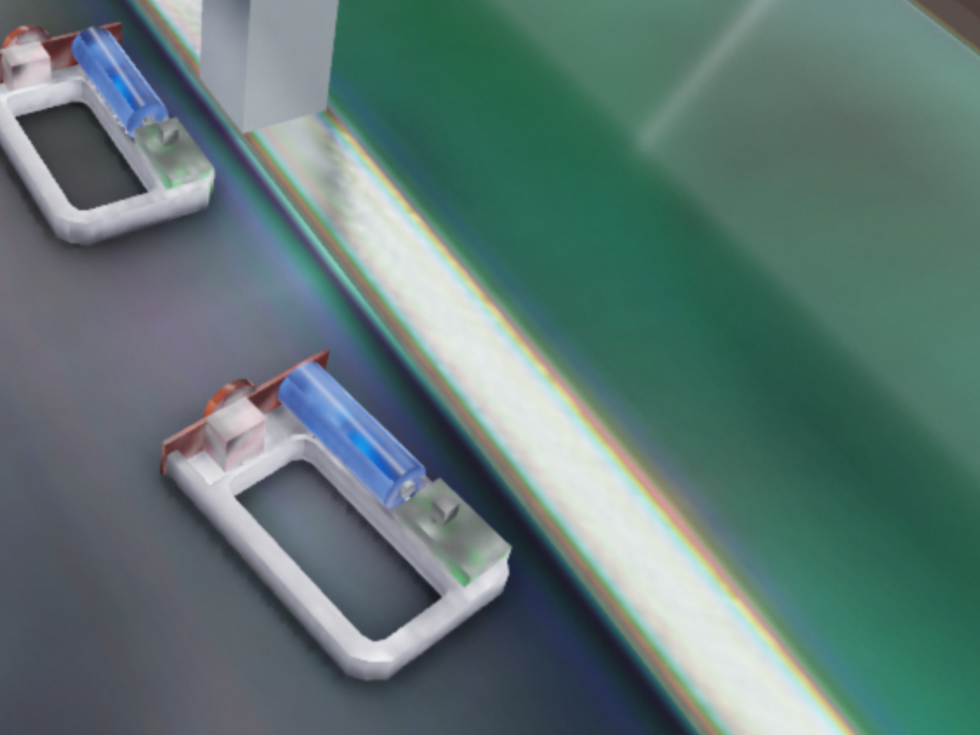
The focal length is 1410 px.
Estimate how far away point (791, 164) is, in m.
0.591
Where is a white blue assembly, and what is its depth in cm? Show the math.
Location: (146, 134)
Edge pixels: (18, 175), (152, 90)
Size in the image = √((152 − 18)² + (175 − 90)²) = 159 px
Actual size ≈ 6.1 cm
Depth = focal length × actual size ÷ size in the image = 1410 × 6.1 ÷ 159 = 54.1 cm
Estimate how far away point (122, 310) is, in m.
0.490
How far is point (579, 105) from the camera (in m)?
0.599
